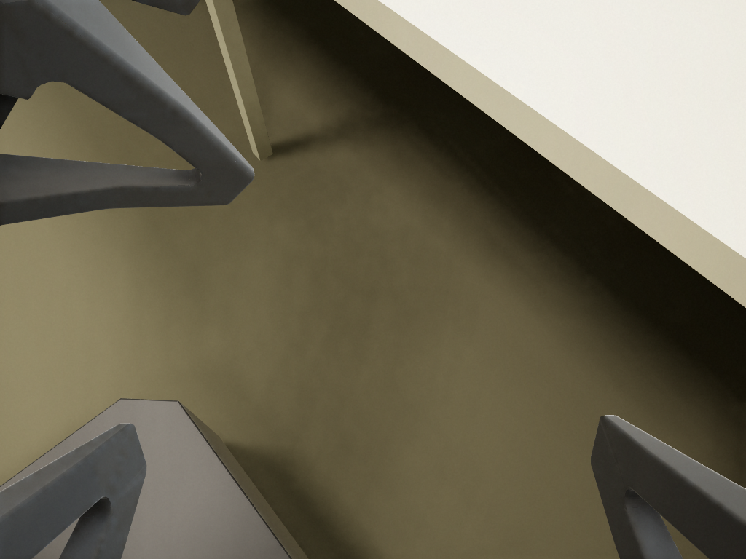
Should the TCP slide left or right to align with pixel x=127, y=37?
Left
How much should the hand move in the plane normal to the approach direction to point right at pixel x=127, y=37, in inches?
1.9 in left, 3.1 in up
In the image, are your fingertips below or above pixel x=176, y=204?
Below
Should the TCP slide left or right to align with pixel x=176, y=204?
Left
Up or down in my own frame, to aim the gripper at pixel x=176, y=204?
Up
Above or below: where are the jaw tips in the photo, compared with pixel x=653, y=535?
Above
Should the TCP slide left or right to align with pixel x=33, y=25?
Left
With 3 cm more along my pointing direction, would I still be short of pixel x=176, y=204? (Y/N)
Y
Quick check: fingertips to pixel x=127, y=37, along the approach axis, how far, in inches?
Roughly 1.2 in
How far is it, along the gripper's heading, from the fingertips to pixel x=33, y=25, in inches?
Roughly 0.2 in
